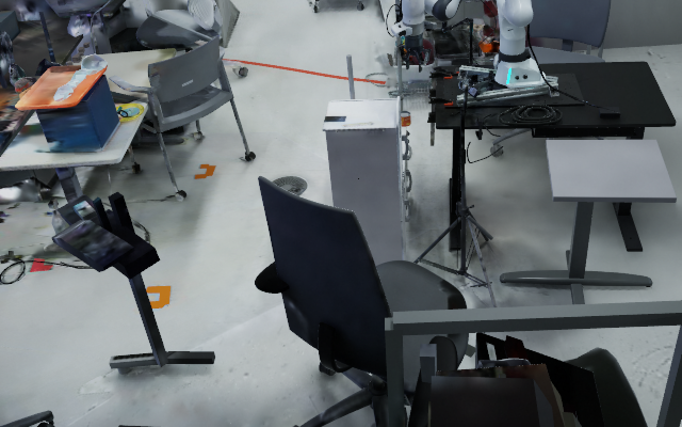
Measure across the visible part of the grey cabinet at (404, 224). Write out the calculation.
True span ≈ 27.7 cm
Edge pixels: (401, 256), (408, 199)
Span in the image = sqrt((408 - 401)^2 + (256 - 199)^2) = 57 px
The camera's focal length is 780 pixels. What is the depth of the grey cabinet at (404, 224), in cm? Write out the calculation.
Depth = focal length * true span / span in the image = 780 * 27.7 / 57 = 379.1 cm
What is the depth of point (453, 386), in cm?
196.7
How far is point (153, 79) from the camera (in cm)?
400.6
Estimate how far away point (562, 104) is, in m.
3.431
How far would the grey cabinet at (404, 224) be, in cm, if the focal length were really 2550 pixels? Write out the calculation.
Depth = focal length * true span / span in the image = 2550 * 27.7 / 57 = 1239.2 cm
